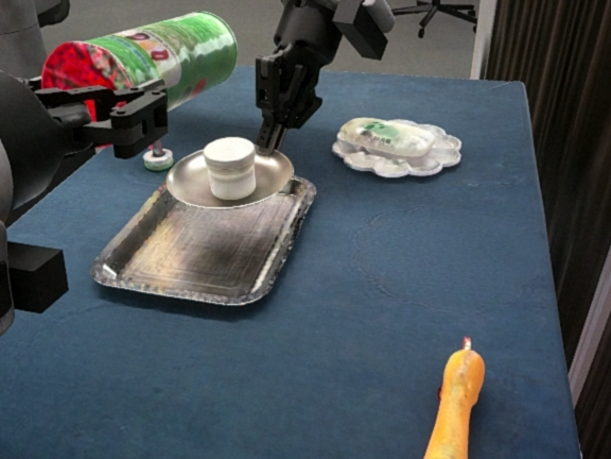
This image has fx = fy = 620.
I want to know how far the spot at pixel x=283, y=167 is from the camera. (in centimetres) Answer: 69.5
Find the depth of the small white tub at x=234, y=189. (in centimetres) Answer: 64.4
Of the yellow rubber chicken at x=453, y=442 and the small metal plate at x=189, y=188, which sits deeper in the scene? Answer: small metal plate
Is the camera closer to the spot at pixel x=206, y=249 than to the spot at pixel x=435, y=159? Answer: yep
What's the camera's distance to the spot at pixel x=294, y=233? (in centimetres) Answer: 66.0
